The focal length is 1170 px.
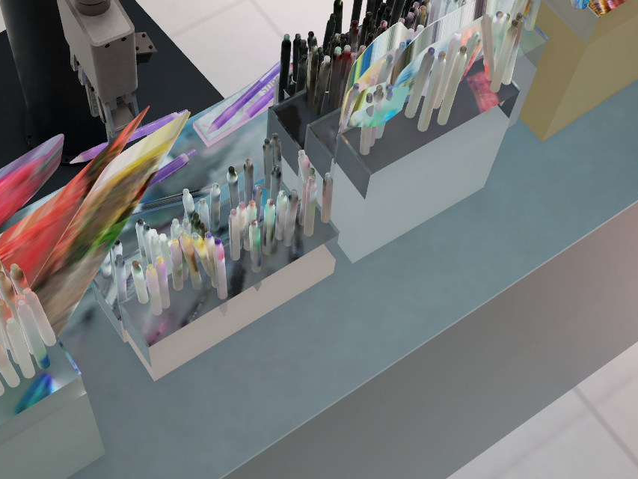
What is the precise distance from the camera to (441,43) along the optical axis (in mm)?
1053

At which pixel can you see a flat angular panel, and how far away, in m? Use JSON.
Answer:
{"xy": [356, 118], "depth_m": 1.045}

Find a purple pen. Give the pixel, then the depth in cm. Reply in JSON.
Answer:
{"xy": [221, 117], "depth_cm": 131.3}

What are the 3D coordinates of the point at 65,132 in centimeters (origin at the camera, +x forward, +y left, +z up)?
(211.5, 45.8, 19.2)

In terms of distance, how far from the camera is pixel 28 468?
3.437ft

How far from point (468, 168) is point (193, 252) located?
328mm

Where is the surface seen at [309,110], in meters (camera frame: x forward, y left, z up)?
(1.223, 0.010, 0.135)

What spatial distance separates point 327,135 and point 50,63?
0.905 meters

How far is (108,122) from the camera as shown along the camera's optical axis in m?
1.179

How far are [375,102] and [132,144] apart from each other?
124.6cm

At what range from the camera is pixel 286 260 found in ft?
3.820

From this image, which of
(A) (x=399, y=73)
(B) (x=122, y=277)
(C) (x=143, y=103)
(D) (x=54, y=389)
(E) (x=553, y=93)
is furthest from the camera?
(C) (x=143, y=103)

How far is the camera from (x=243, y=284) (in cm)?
114.8

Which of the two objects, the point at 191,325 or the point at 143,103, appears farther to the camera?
the point at 143,103

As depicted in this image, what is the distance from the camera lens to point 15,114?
2.231 metres

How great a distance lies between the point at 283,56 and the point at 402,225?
22.1 centimetres

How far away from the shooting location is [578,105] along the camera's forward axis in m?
1.328

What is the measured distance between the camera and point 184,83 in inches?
90.19

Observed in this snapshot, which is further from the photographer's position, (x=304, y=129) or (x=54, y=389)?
(x=304, y=129)
